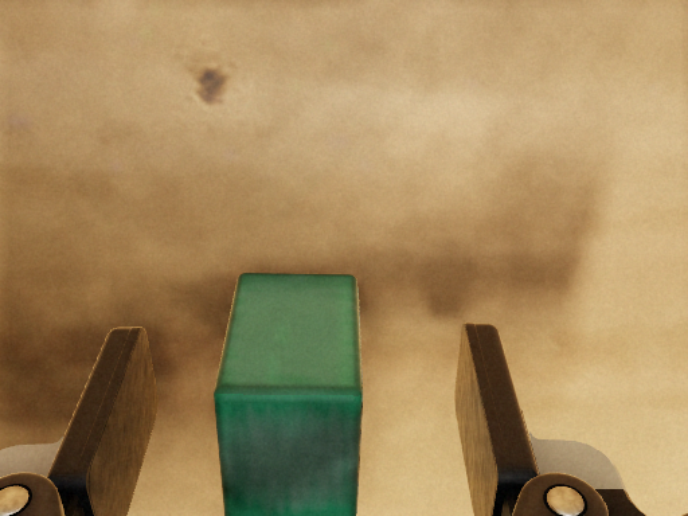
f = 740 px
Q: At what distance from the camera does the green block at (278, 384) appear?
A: Looks like 0.127 meters.
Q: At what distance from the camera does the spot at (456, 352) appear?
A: Looks like 0.171 meters.
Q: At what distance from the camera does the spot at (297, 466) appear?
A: Looks like 0.134 meters.
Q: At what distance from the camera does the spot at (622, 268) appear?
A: Looks like 0.159 meters.
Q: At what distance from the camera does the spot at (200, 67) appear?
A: Looks like 0.135 meters.
